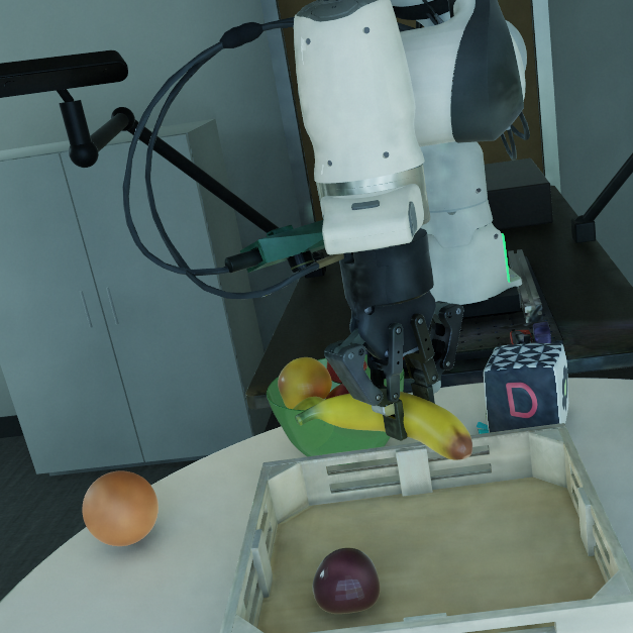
The estimated depth of the spot at pixel (249, 25) from the camera is 0.761 metres.
Going straight from the spot at pixel (431, 540) to the spot at pixel (249, 25) covers 0.474 metres.
Looking at the dark purple fruit at (353, 582) and the orange fruit at (113, 501), the one further back is the orange fruit.
